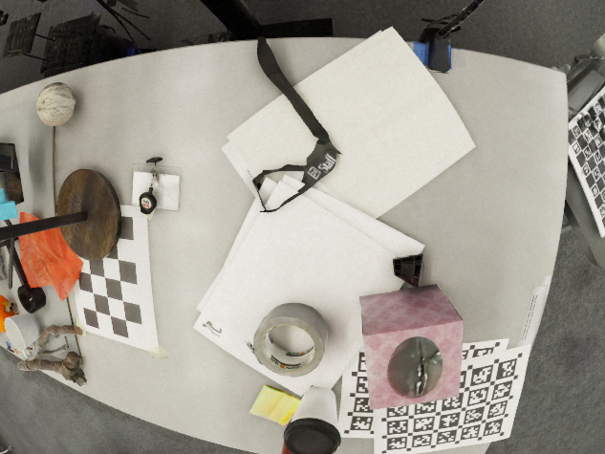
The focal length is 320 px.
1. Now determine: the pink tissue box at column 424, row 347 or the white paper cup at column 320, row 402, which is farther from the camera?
the white paper cup
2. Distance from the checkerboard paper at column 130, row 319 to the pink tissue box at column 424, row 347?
about 50.5 centimeters
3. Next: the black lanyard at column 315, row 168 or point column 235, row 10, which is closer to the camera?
the black lanyard at column 315, row 168
